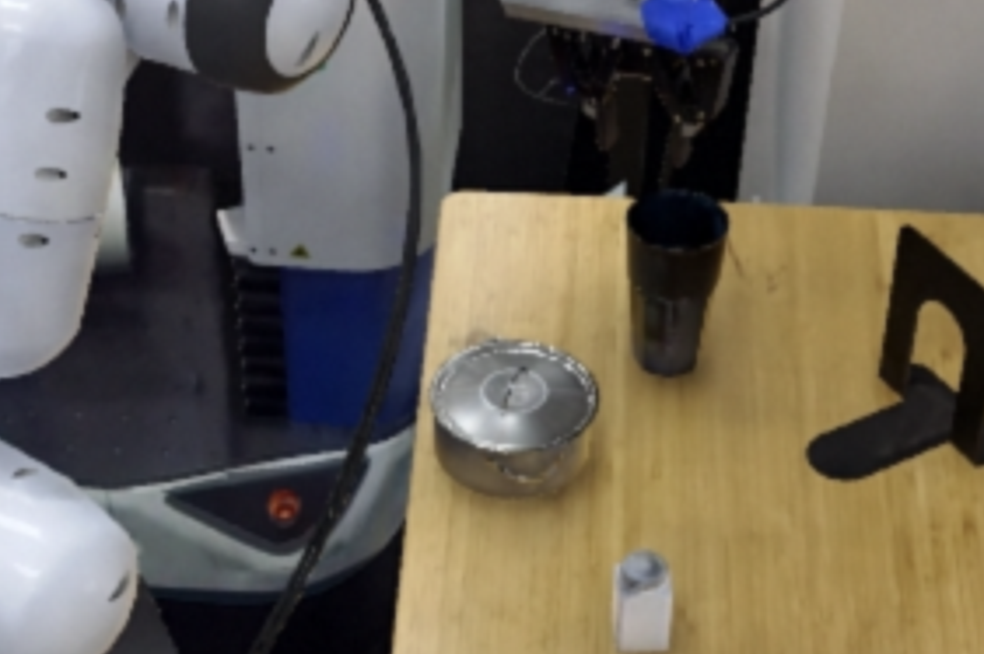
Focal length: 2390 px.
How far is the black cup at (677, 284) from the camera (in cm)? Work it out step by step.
Physical span: about 14.4 cm
Opposite edges: (677, 189), (677, 377)
Apparent span = 377 - 189 = 188 px
Depth = focal length * physical span / apparent span = 2390 * 14.4 / 188 = 183.1 cm
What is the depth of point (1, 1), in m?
1.14
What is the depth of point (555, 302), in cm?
189.0
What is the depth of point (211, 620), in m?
2.50
